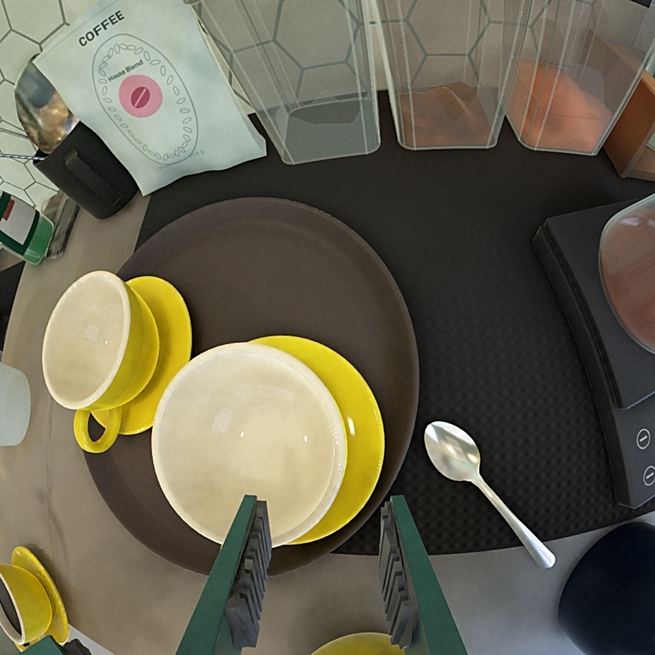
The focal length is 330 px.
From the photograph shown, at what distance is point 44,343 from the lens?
0.182m

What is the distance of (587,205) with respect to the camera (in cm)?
20.3

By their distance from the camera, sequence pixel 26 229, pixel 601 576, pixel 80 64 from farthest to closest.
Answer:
pixel 26 229 → pixel 80 64 → pixel 601 576

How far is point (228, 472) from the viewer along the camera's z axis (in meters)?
0.174

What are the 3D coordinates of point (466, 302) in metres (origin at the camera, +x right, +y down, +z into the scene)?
(0.091, -0.016, 0.204)

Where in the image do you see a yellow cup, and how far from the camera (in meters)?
(245,401), 0.188 meters

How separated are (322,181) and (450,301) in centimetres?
14.4

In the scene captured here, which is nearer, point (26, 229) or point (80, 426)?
point (80, 426)

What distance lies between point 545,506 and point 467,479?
0.060 m

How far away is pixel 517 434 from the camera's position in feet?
0.569

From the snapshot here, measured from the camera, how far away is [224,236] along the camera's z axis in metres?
0.256

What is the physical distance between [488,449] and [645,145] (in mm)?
281

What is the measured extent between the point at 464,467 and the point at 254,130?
1.056 feet

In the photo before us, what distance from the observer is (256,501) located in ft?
0.313

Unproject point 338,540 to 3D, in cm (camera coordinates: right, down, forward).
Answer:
(0.6, 11.8, 16.0)

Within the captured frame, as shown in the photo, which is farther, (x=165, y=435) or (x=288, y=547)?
(x=288, y=547)

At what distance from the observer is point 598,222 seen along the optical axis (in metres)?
0.170

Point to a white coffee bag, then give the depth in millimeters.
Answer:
(185, 121), 232 millimeters

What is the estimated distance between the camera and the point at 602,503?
143 millimetres
